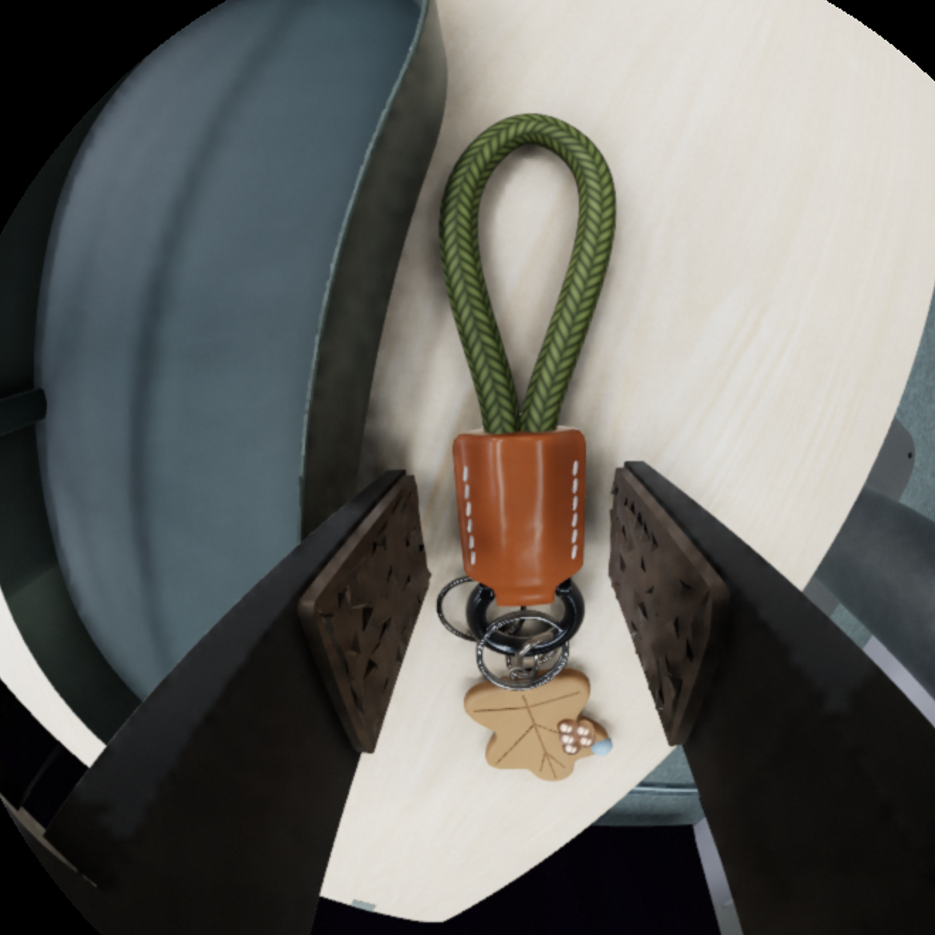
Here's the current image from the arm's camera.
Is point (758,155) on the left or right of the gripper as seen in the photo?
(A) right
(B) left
A

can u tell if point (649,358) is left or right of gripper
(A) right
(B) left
A

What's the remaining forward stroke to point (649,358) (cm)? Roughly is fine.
1 centimetre

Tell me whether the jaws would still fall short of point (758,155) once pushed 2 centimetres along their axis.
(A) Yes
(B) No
B

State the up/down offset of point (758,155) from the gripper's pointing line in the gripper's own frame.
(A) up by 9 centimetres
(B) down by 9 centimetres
A

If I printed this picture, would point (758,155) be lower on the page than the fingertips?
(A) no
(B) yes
A

